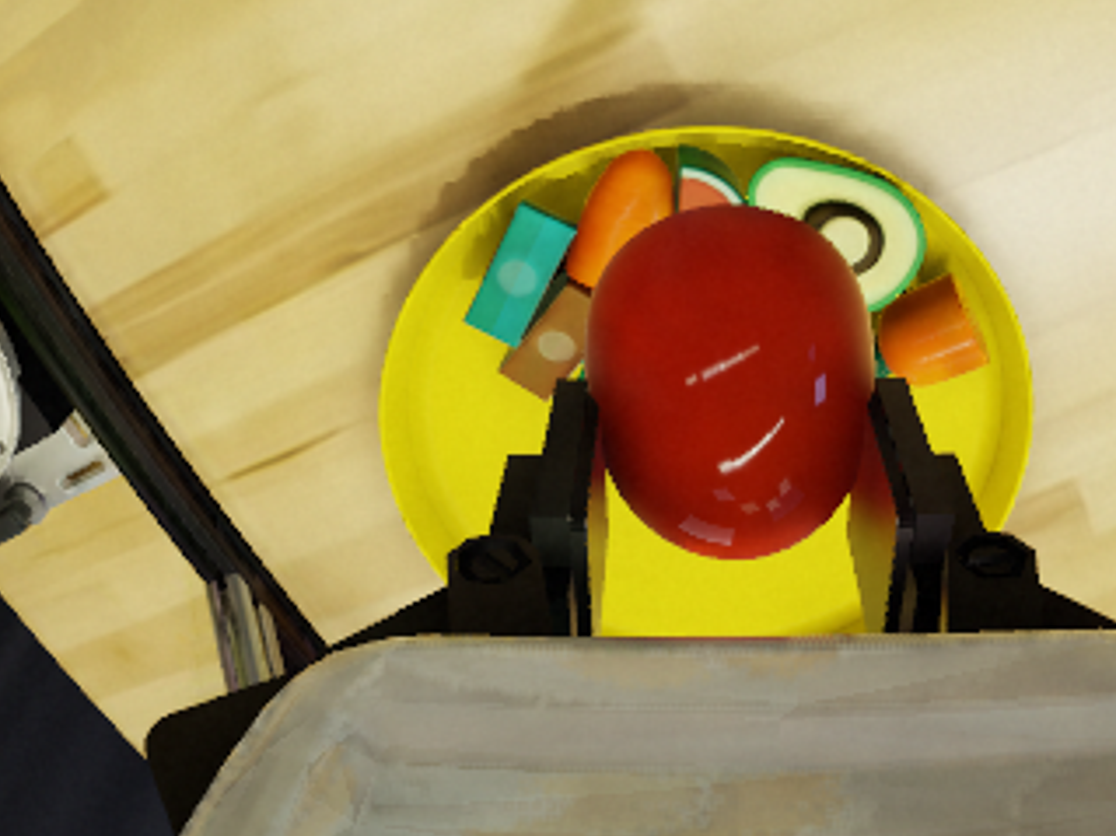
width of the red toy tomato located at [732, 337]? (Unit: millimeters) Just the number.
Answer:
43
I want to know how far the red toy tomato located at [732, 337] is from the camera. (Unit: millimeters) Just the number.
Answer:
156
